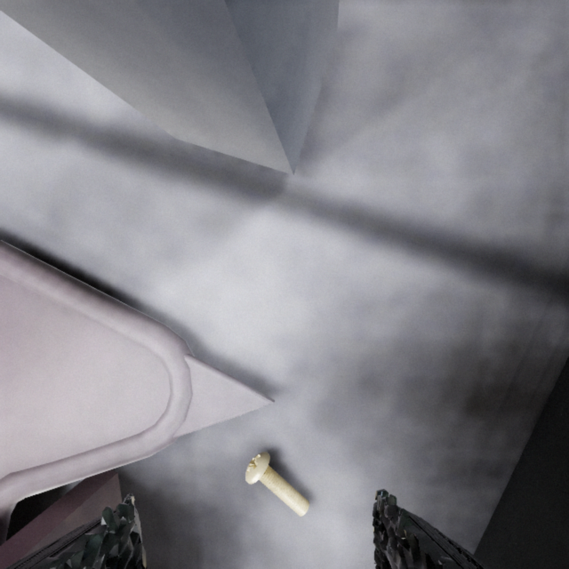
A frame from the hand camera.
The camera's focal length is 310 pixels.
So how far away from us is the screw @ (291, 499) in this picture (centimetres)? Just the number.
11.6
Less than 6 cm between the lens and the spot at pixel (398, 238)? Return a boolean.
false
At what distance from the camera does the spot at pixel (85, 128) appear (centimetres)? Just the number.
11.4
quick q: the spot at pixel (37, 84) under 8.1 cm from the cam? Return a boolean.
false
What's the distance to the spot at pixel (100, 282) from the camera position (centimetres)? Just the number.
12.1
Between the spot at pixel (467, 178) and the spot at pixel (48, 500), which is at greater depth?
spot at pixel (48, 500)
